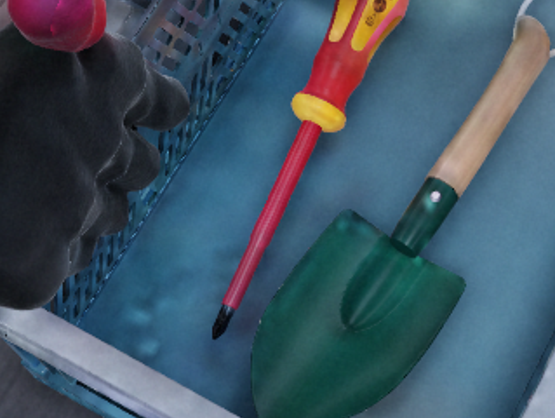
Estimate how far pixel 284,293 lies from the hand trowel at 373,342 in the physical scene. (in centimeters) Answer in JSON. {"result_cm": 4.2}
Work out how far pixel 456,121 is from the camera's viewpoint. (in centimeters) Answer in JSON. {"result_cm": 60.2}
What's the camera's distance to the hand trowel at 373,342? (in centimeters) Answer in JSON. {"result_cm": 55.7}
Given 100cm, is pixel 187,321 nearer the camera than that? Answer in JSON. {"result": true}
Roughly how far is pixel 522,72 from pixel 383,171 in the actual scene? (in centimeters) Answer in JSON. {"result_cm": 7.6}
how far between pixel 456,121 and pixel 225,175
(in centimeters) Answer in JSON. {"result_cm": 10.7}
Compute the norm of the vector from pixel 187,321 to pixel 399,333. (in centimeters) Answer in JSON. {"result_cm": 9.2}
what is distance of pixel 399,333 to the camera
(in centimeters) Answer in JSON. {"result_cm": 55.7}
